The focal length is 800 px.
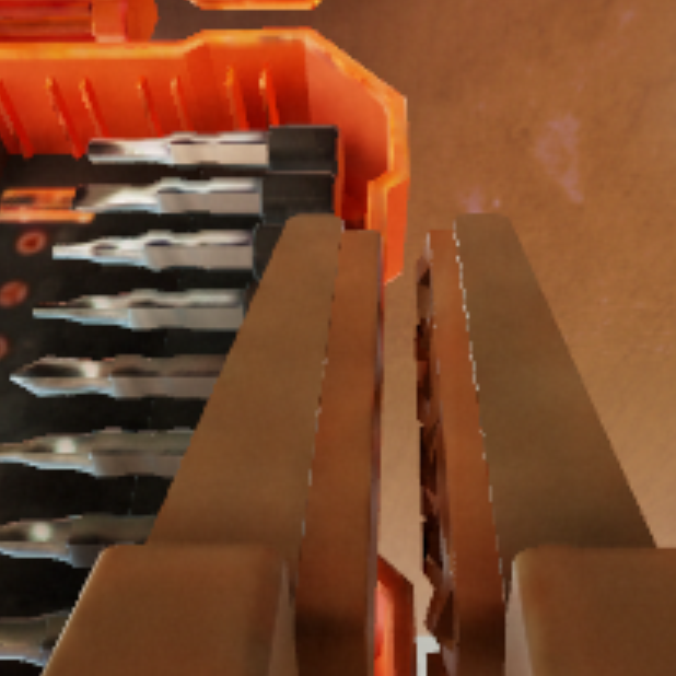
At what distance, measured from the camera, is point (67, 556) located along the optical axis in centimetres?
6.7

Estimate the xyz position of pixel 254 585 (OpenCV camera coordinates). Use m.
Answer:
(-0.003, 0.009, 0.030)

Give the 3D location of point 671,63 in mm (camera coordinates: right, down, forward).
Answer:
(54, -45, 122)

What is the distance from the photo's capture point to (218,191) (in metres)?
0.086

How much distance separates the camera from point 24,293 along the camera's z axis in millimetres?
91

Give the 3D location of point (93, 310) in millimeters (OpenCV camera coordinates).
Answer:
(-24, -3, 79)

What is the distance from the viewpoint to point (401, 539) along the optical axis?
0.963 feet

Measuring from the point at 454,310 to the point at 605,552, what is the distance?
2.4cm

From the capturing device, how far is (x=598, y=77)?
12.5 cm

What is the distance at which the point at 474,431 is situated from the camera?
0.042 m

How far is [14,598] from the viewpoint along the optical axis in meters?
0.073

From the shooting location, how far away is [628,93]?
0.419ft

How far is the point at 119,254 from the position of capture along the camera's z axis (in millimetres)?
84
